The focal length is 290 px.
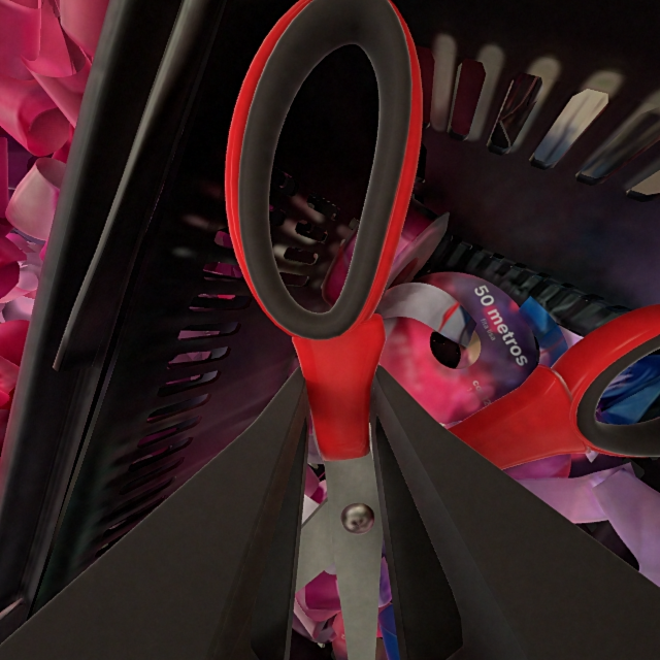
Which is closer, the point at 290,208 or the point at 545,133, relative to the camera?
the point at 545,133

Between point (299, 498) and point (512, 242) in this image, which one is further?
point (512, 242)

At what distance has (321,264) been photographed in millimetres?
191

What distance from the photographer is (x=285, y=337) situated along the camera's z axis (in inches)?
7.90

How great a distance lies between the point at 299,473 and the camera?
0.073 meters

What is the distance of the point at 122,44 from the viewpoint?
0.234 feet

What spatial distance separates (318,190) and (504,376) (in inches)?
6.39

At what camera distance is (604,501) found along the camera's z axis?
0.506 feet

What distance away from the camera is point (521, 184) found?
0.116m

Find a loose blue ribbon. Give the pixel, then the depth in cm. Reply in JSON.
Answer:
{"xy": [553, 348], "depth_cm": 17.3}

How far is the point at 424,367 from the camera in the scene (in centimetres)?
19.1

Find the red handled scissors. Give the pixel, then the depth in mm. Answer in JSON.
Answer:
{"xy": [342, 531], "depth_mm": 87}

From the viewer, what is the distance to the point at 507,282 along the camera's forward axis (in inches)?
8.81

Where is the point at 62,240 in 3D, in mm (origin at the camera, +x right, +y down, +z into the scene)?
(-76, -25, 82)

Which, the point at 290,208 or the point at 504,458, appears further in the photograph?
the point at 290,208

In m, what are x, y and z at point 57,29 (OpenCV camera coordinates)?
(-0.104, -0.114, 0.110)

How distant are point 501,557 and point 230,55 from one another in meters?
0.124

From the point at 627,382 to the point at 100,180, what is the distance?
30.0 cm
